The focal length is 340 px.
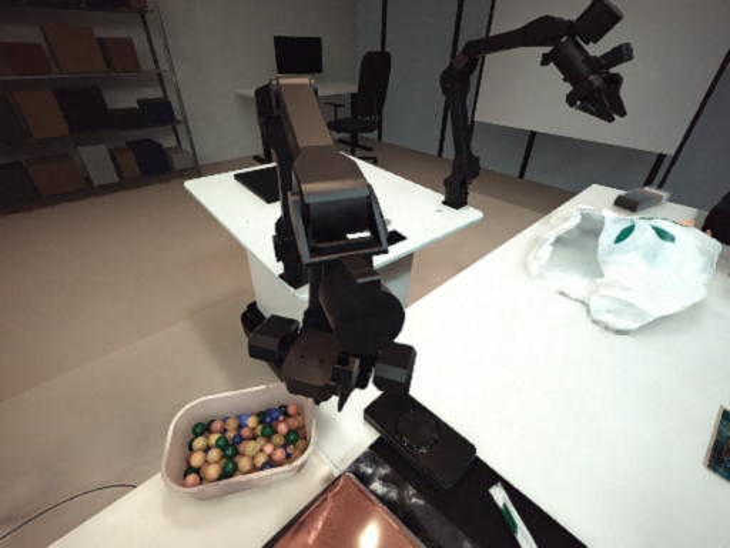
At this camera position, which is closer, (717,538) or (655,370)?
(717,538)

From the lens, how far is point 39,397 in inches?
53.23

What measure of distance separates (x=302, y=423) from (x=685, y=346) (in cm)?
67.9

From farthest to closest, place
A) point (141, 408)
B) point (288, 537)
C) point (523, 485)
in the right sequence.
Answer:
point (141, 408) > point (523, 485) > point (288, 537)

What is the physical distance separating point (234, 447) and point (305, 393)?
17.5 cm

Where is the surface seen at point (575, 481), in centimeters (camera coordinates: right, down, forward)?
(25.9, 25.5, 41.7)

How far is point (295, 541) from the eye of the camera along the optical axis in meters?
0.35

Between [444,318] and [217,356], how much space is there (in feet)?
4.07

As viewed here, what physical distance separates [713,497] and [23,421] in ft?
6.29

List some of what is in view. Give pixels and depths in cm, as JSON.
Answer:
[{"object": "power bank", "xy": [422, 434], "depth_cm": 44.0}, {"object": "thin white strip", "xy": [498, 495], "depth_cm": 38.8}, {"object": "white plastic bag", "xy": [606, 264], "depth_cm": 71.5}]

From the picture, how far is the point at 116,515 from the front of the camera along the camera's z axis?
380mm

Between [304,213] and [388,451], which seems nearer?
[304,213]

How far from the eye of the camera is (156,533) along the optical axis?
36.7cm

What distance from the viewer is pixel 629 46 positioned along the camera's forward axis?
679 millimetres

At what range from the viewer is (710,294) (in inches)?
28.98

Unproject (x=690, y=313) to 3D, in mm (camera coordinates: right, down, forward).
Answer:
(657, 79, 684)

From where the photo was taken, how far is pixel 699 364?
1.883 ft

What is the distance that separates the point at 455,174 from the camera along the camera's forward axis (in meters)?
1.03
